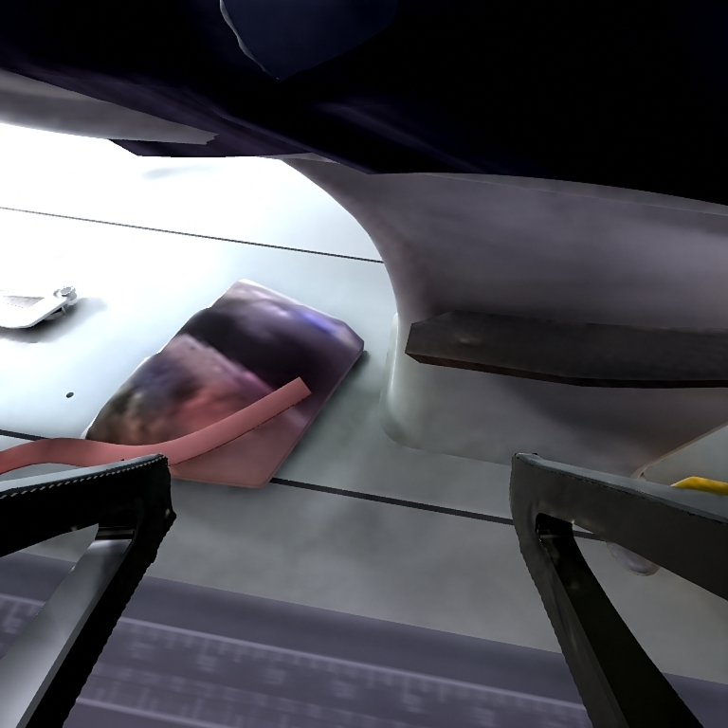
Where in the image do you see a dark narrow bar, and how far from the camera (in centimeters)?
(606,358), 9.7 centimeters

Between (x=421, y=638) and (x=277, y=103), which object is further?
(x=421, y=638)

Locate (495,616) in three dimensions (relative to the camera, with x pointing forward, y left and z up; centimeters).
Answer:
(14.5, -5.3, -10.3)

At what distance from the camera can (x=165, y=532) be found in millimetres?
76

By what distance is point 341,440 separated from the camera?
18.7cm

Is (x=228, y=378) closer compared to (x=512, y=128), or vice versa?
(x=512, y=128)

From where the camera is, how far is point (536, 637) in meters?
0.14

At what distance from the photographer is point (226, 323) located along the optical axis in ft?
0.66

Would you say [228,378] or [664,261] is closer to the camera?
[664,261]

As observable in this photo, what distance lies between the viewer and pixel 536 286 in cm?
10.1

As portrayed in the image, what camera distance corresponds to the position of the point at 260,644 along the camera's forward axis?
0.445 feet

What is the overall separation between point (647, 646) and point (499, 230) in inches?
6.83

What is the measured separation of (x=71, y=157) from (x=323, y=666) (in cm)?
46.8

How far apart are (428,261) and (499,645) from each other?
0.486 feet

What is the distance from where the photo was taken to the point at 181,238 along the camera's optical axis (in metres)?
0.28

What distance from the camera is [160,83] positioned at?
0.07 m

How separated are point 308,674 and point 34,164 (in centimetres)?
46.9

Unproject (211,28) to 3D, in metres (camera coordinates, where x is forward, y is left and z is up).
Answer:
(0.063, 0.027, 0.059)
